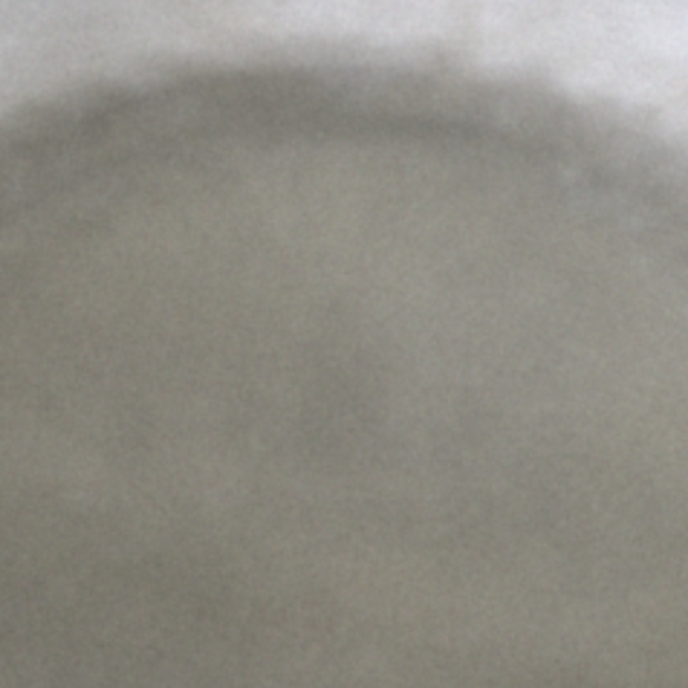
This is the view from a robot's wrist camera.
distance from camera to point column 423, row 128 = 4.5 inches.
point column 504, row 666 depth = 5.2 inches.
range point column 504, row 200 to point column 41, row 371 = 1.5 inches.
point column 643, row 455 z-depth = 4.9 inches.
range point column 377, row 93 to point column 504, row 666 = 1.9 inches.
